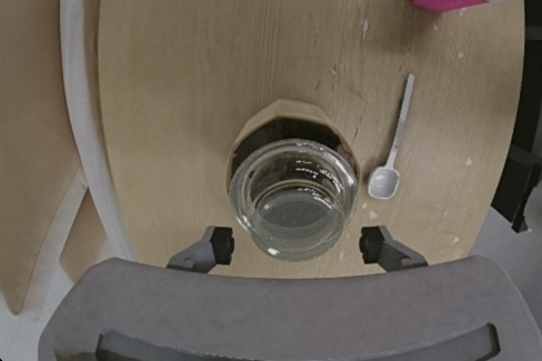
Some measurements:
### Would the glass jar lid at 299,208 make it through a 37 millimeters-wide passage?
no

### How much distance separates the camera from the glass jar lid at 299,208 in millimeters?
roughly 144 millimeters

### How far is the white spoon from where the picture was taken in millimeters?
roughly 334 millimeters

